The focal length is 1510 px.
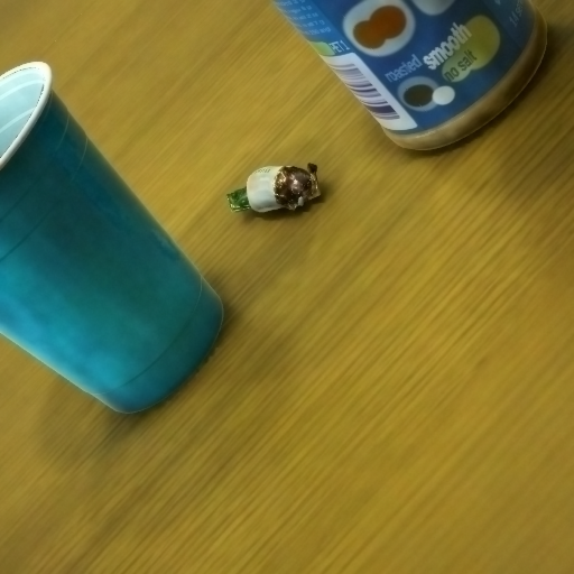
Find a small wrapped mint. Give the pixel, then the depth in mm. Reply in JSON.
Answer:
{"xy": [298, 184], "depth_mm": 614}

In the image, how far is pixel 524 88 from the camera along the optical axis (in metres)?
0.558

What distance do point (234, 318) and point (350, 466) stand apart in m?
0.130

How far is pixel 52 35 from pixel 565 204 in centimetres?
61.5

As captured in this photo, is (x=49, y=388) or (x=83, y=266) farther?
(x=49, y=388)

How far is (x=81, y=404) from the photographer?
2.077 feet

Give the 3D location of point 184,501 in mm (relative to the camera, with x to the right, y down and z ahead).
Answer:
(-36, 75, 529)

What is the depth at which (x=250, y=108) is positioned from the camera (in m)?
0.722

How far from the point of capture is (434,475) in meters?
0.447

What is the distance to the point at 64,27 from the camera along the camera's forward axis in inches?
40.53

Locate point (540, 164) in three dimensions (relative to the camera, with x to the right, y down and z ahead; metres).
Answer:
(0.087, -0.042, 0.521)

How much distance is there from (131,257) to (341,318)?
0.083 metres

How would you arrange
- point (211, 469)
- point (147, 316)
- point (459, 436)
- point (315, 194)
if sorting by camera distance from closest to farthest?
point (459, 436)
point (211, 469)
point (147, 316)
point (315, 194)

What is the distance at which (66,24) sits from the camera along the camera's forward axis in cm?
103.1

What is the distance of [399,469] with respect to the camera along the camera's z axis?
460mm

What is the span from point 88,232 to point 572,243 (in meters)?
0.176

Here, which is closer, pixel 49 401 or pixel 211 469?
pixel 211 469

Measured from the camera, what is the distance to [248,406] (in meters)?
0.543
